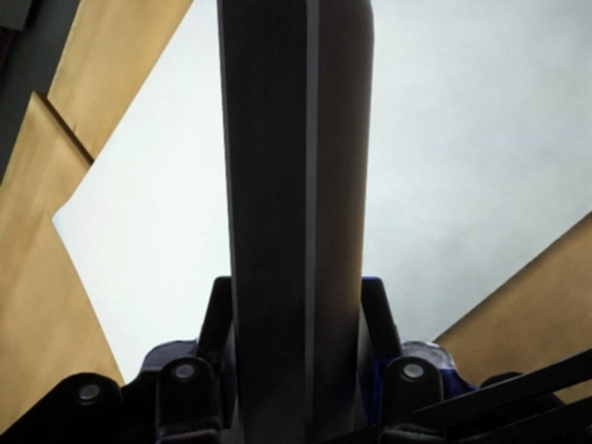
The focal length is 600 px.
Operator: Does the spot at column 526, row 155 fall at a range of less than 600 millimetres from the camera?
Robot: Yes.
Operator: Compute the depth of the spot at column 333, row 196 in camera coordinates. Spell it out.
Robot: One hundred fifteen millimetres.
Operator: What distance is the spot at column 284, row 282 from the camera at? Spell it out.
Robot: One hundred forty-seven millimetres.
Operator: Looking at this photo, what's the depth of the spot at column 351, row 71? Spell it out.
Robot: One hundred nine millimetres.
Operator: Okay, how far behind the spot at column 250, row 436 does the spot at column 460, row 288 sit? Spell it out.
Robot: One hundred fifty-three millimetres.
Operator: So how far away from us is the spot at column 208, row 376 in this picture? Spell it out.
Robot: One hundred twenty-four millimetres.
